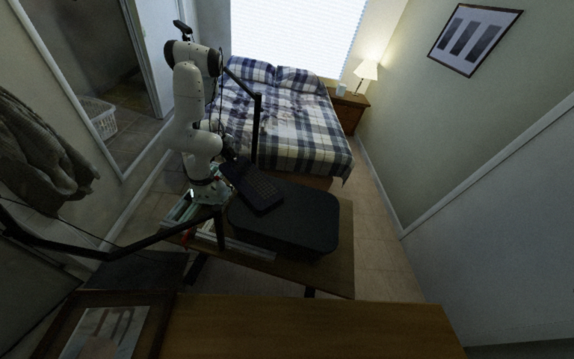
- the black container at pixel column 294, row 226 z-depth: 0.86 meters.
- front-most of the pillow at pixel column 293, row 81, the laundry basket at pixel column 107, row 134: The laundry basket.
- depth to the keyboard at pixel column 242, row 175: 0.99 meters.
